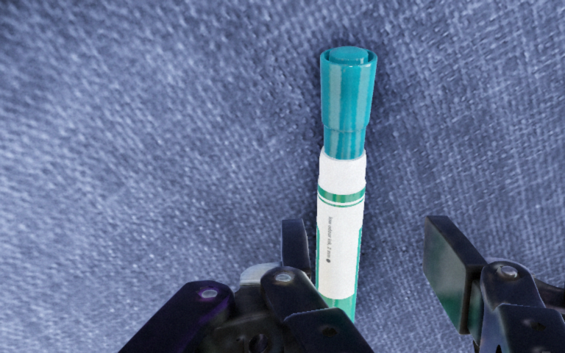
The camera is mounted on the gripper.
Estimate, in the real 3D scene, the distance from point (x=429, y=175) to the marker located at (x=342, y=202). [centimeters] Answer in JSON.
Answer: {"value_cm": 4.0}
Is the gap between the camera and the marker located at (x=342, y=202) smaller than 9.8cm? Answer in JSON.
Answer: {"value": false}
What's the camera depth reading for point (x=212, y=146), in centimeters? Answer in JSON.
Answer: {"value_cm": 18.4}
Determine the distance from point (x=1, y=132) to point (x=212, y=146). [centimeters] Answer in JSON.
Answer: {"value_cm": 7.4}
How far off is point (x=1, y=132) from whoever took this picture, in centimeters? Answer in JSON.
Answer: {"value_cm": 17.7}
